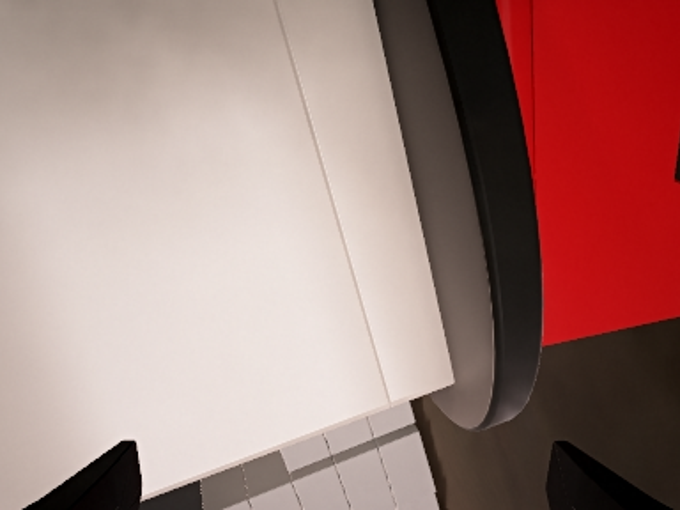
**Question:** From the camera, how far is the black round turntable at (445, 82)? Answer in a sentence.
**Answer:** From the lens, the black round turntable at (445, 82) is about 0.193 meters away.

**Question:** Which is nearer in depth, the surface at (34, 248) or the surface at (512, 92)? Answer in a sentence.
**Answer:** Between the surface at (34, 248) and the surface at (512, 92), the one closer to the camera is the surface at (512, 92).

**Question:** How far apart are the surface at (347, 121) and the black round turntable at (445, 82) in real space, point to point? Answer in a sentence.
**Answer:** The vector from the surface at (347, 121) to the black round turntable at (445, 82) has a length of 0.066 meters.

